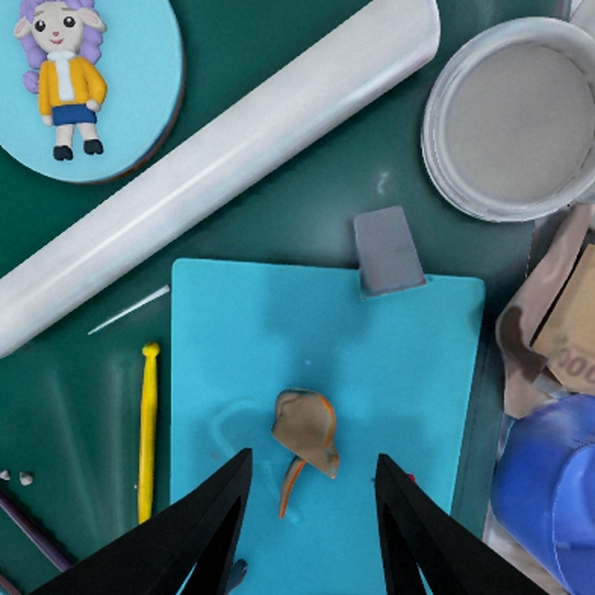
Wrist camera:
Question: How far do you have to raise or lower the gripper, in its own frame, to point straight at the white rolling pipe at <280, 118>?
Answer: 0.119 meters up.

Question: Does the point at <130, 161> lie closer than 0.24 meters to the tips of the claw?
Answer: Yes.

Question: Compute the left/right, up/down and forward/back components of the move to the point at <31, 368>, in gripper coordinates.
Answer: 0.147 meters left, 0.014 meters up and 0.043 meters forward.

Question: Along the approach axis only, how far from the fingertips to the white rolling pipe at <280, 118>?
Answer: 0.030 meters.

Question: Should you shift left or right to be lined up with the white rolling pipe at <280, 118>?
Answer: Left.

